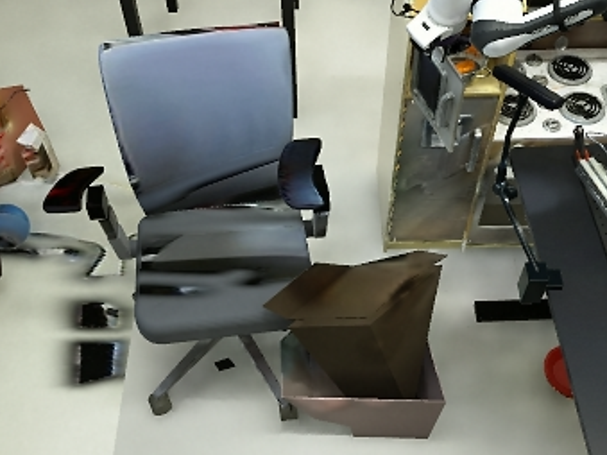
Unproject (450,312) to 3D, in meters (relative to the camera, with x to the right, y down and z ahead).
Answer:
(0.490, 0.285, 2.557)

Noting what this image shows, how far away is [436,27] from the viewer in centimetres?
159.3

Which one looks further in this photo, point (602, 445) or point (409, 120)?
point (409, 120)

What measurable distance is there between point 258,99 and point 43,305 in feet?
3.862

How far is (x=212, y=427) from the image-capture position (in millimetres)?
2323

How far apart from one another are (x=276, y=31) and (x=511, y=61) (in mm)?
629

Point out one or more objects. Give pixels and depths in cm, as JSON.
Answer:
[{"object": "tall carton", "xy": [371, 355], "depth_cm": 204.1}, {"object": "chair", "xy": [215, 140], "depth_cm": 200.8}]

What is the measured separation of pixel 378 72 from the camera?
129.04 inches

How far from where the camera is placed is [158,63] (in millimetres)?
1888

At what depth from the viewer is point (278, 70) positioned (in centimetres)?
191.9

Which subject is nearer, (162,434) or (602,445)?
(602,445)

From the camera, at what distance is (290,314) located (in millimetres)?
1939

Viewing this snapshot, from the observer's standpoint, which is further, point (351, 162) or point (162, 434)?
point (351, 162)

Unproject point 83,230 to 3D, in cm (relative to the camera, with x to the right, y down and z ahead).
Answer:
(-81.6, 1.0, 279.4)

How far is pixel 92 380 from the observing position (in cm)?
242.4

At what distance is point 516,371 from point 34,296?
1.637 meters

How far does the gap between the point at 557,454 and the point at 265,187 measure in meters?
1.166

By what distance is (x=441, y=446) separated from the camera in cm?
227.7
